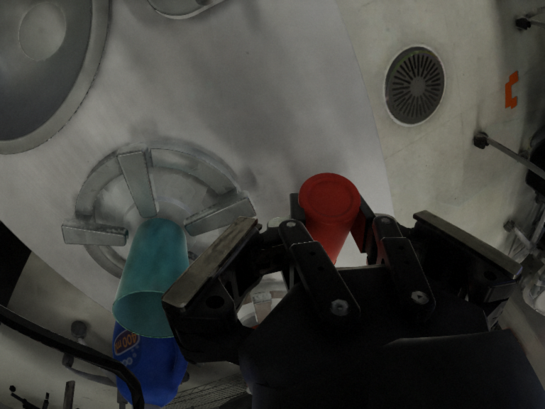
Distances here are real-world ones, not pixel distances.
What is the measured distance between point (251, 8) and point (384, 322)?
0.538 feet

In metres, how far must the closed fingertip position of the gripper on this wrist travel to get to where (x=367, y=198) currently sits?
0.08

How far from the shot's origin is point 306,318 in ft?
0.26

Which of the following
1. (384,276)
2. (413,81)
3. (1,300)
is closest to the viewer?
(384,276)

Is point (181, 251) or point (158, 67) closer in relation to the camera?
point (158, 67)

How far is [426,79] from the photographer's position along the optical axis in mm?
656

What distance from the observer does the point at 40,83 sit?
155mm

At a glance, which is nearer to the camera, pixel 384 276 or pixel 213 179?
pixel 384 276

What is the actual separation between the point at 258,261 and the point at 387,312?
6.1 centimetres

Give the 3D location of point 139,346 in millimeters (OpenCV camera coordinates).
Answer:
(-108, 116, 190)

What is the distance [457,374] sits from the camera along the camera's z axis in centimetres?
3.3

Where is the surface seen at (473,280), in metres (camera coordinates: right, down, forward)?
(0.076, 0.029, 0.085)

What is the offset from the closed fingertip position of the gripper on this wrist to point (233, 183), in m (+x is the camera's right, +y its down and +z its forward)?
(-0.058, -0.015, 0.012)

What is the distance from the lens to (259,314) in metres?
0.25

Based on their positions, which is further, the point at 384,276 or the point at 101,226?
the point at 101,226

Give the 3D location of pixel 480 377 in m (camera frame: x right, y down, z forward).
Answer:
(0.034, 0.029, 0.031)

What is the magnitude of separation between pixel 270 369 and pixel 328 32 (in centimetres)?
17.6

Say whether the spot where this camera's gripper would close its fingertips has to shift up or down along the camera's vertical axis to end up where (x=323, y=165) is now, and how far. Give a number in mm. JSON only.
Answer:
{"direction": "up", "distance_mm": 31}

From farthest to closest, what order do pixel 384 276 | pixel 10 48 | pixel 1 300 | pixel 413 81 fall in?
pixel 413 81, pixel 1 300, pixel 10 48, pixel 384 276

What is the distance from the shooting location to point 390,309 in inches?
3.08

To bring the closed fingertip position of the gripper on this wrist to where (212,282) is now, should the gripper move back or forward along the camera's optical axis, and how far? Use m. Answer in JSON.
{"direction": "back", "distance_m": 0.083}

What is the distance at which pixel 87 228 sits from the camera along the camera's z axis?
0.16 metres

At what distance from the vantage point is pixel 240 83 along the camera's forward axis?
0.16 metres

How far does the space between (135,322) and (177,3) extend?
0.18 meters

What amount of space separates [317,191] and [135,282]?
4.30 inches

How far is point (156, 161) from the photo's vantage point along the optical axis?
0.525ft
